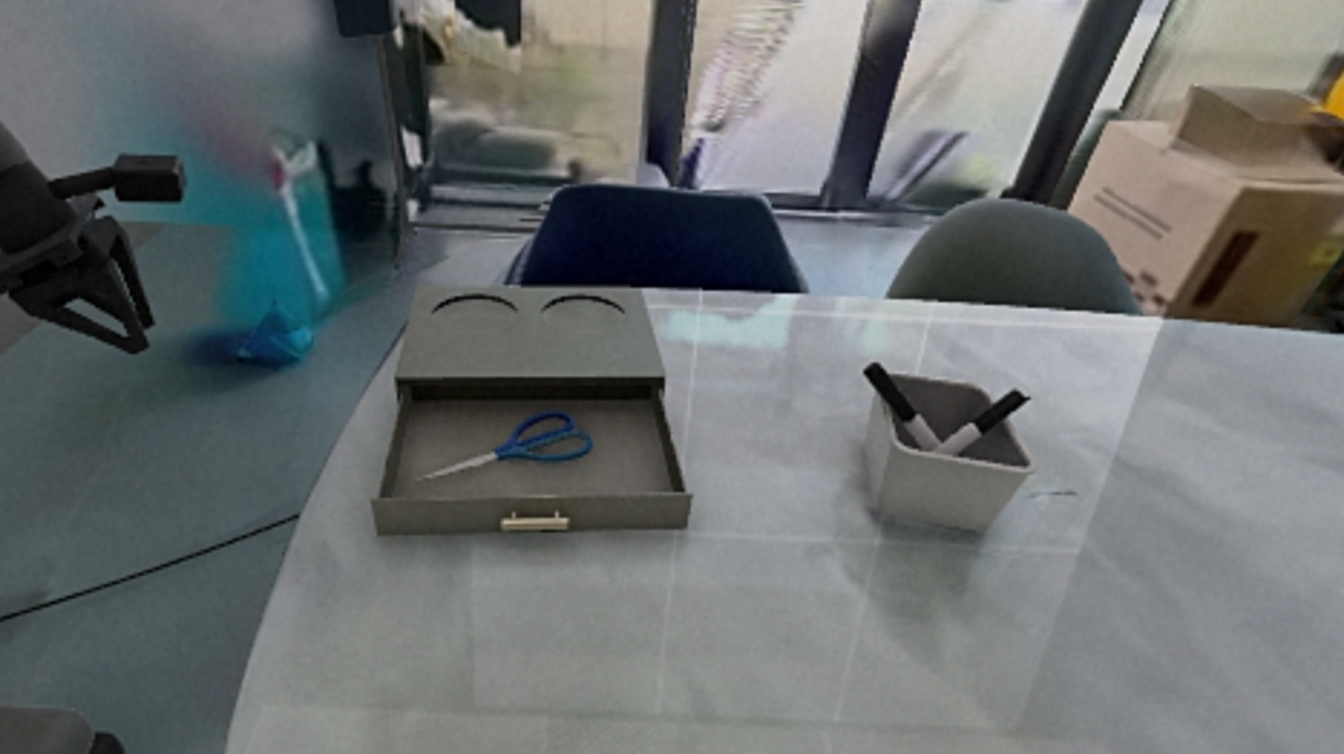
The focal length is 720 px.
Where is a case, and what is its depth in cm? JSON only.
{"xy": [479, 343], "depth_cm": 67.3}
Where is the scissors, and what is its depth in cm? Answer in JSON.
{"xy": [510, 447], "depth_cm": 61.1}
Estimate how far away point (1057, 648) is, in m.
0.481
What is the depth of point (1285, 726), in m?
0.442
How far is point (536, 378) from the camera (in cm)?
63.4
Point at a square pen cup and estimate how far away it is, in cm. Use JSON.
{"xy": [913, 493], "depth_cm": 55.2}
